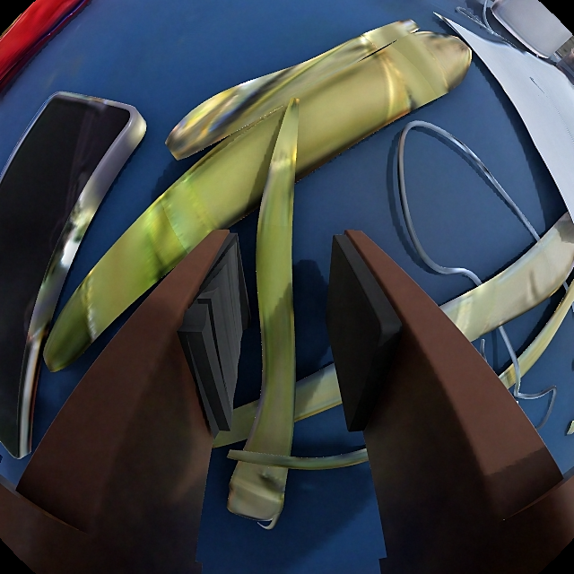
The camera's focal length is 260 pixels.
After a 4 inches push forward along its pointing axis, is the end effector still shy of the white paper sheet located at [545, 147]? Return a boolean.

False

After a 0.4 inches push forward along its pointing axis, is the end effector still shy of pixel [337, 141]? Return a boolean.

True

After a 1.1 inches push forward along its pointing axis, is the end effector still shy of pixel [56, 204]? Return a boolean.

False

After a 2 inches push forward along its pointing axis, is the end effector still shy of pixel [319, 155]? Return a boolean.

False

Please check if the fingers are aligned to pixel [337, 141] within 2 inches. Return a boolean.

True

Calculate the gripper-frame translation, excluding approach, that aligns the gripper with the white paper sheet located at [545, 147]. [inches]

Centering the claw on the white paper sheet located at [545, 147] means moving it 5.5 inches to the right and 2.3 inches up.

what sideways move puts the gripper in line with pixel [56, 204]? [inches]

Laterally, pixel [56, 204] lies away from the gripper tips by 3.2 inches to the left.

